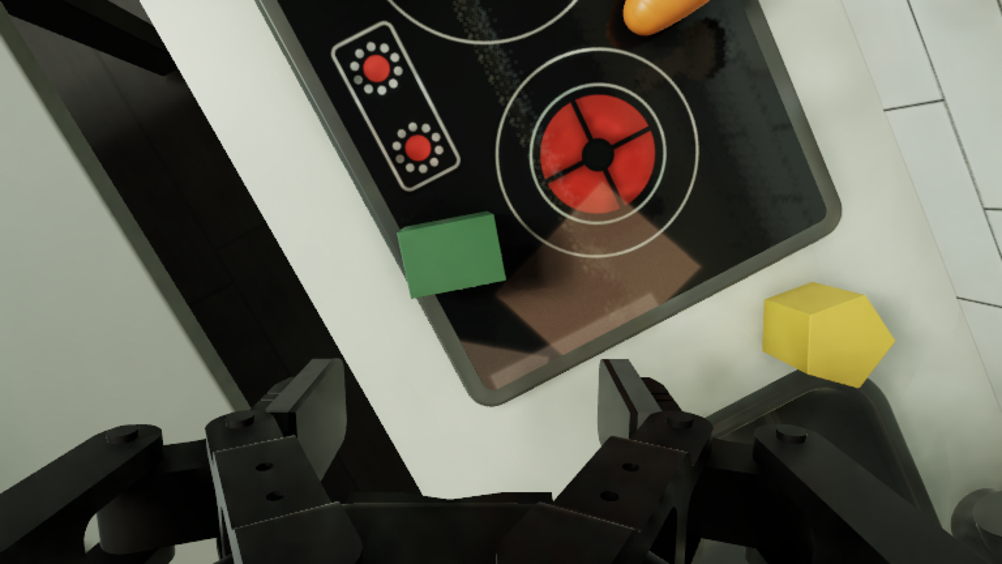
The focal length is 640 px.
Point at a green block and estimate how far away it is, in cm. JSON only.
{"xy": [459, 266], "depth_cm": 24.3}
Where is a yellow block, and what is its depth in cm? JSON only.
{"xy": [822, 347], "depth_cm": 26.3}
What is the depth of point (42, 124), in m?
0.371
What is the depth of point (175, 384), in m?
0.399
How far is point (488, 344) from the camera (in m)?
0.288
